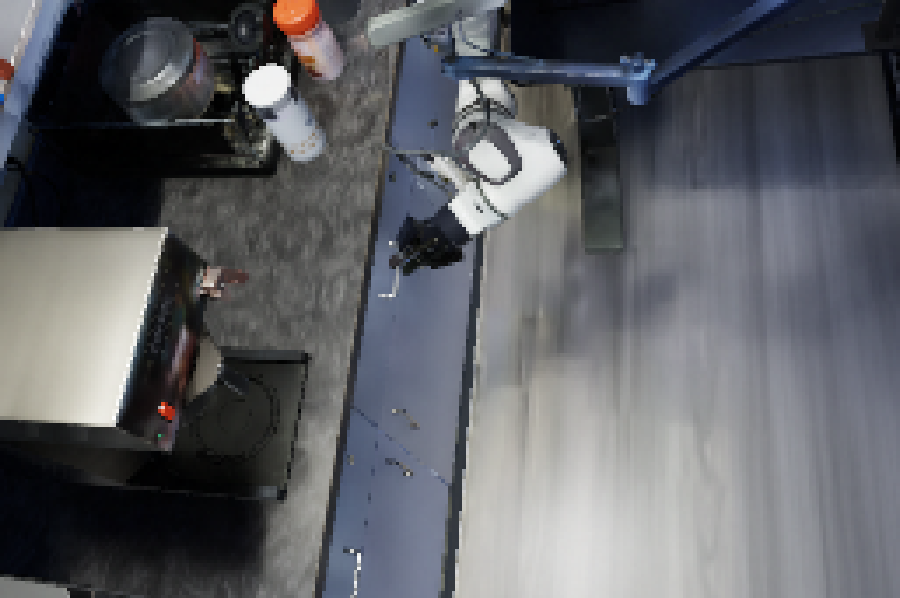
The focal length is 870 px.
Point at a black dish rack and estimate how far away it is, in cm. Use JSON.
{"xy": [208, 152], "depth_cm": 145.6}
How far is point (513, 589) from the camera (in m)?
1.89
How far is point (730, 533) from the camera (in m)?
1.83
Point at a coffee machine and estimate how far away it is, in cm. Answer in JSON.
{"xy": [61, 312], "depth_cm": 92.7}
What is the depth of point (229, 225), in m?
1.48
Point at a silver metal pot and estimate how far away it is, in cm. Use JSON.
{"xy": [166, 57], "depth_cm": 137.4}
